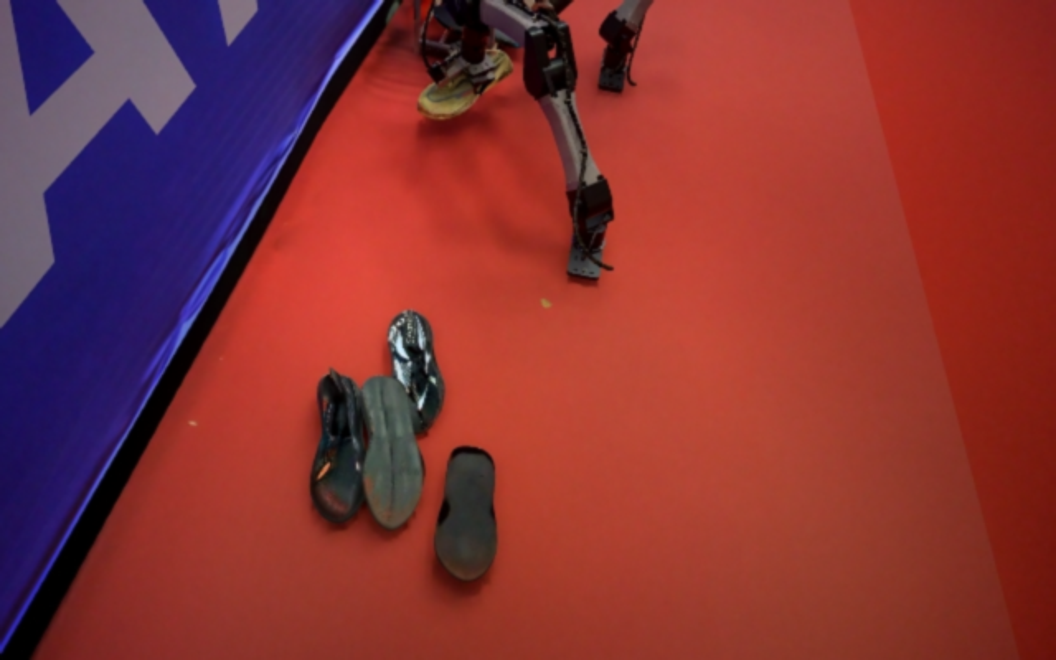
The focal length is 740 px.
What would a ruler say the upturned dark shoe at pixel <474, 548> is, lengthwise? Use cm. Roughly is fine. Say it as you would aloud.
twenty-three centimetres
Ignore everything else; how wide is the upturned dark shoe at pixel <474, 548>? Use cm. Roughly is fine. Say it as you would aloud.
nine centimetres
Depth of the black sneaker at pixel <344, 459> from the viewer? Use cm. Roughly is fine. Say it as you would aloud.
one hundred nineteen centimetres
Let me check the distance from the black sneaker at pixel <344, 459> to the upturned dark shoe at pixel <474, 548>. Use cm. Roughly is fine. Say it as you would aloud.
twenty-six centimetres
